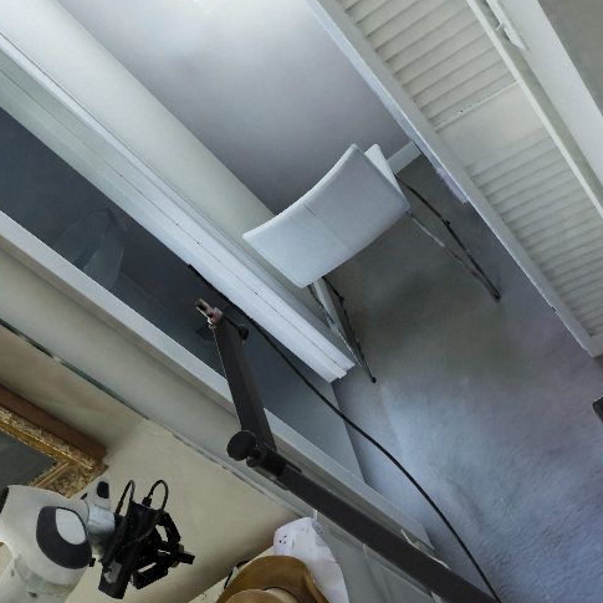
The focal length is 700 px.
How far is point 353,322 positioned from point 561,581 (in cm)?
126.2

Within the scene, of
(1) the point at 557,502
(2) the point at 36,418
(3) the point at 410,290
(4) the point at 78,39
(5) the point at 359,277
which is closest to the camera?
(2) the point at 36,418

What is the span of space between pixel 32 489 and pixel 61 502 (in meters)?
0.047

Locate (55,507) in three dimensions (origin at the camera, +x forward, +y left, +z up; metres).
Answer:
(0.991, 0.351, -0.294)

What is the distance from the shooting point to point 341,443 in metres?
2.438

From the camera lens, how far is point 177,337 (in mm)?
3064

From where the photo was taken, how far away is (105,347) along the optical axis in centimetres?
127.8

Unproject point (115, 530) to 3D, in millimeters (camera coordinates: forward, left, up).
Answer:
(1073, 287, -351)

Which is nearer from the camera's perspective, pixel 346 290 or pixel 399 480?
pixel 399 480

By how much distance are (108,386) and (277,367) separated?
1.717 m

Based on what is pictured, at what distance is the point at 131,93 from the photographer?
2516 millimetres

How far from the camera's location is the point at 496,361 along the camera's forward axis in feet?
7.321

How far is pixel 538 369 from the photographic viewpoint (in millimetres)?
2117

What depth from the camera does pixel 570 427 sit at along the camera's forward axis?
6.402 feet

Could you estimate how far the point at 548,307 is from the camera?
222.5 centimetres

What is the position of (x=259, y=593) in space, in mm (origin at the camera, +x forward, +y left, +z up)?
(1226, 74, -506)

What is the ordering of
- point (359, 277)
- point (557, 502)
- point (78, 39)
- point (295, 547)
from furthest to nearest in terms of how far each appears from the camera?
point (359, 277) → point (78, 39) → point (557, 502) → point (295, 547)

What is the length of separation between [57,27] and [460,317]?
1.673m

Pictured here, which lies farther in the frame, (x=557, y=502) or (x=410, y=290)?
(x=410, y=290)

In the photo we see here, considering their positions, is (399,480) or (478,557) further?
(399,480)

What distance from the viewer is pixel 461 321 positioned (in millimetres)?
2419

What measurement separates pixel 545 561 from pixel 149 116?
1905 millimetres

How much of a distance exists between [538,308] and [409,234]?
0.754 m
